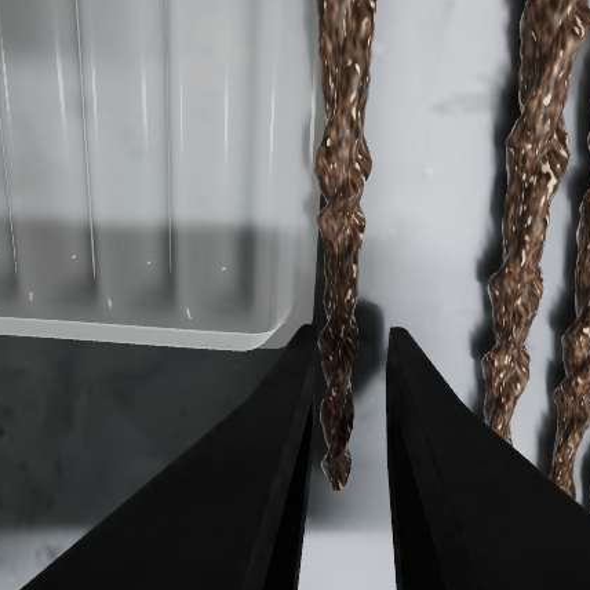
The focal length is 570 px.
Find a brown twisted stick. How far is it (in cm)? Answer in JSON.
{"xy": [517, 280], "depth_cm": 11.1}
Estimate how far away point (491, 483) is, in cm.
6.3
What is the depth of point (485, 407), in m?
0.125
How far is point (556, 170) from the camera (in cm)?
10.3
